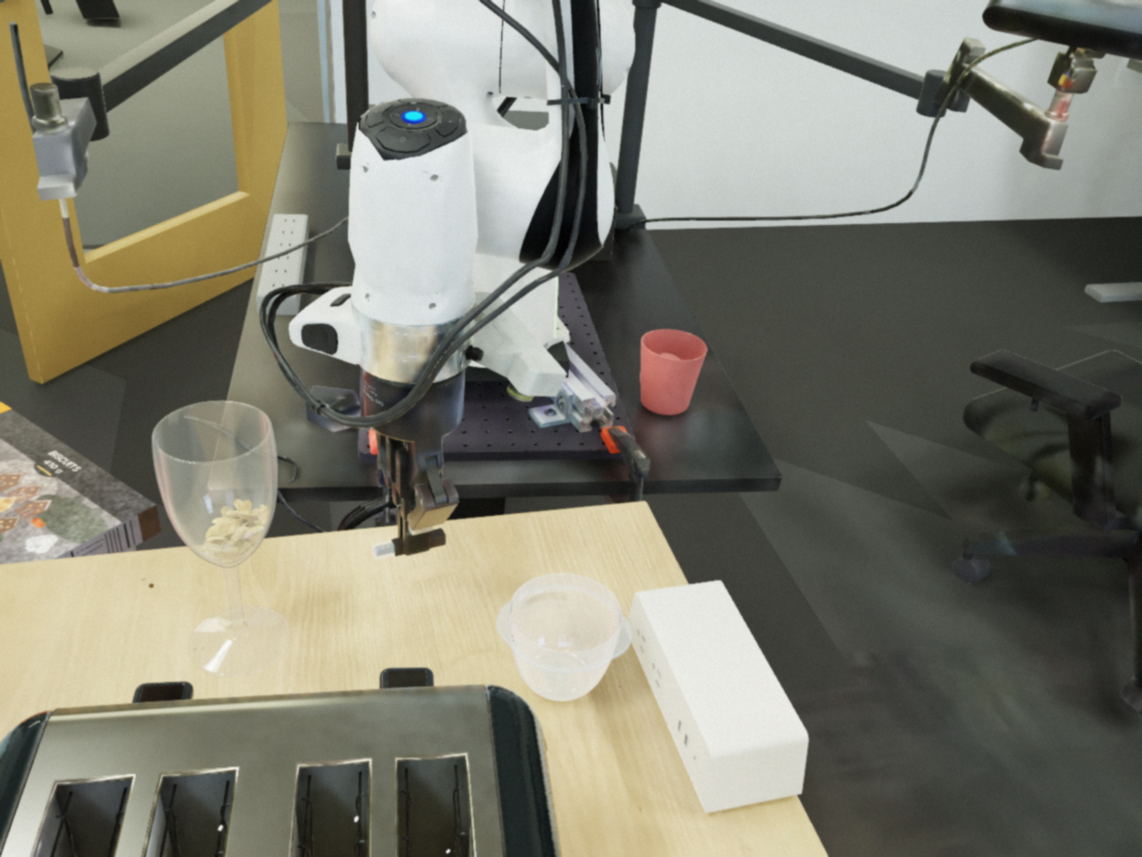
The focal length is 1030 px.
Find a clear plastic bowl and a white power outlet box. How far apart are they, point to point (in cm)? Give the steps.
Clear plastic bowl: pixel (575, 638), depth ≈ 84.5 cm
White power outlet box: pixel (734, 761), depth ≈ 71.4 cm
Difference across the image ≈ 12.3 cm
Depth difference = 84.5 − 71.4 = 13.1 cm
Total distance = √(difference across the image² + depth difference²) = √(12.3² + 13.1²) = 18.0 cm
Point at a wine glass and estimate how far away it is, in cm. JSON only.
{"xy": [212, 470], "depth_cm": 68.9}
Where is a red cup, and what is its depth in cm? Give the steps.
Position in the image: (670, 398)
Opposite edges: (674, 329), (674, 415)
Span in pixels = 415 − 329 = 86 px
True span ≈ 10.3 cm
Distance from the camera = focal length × true span / span in pixels = 1030 × 10.3 / 86 = 123.4 cm
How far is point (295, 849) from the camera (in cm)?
53.9
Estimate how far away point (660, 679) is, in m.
0.797
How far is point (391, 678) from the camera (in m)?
0.612
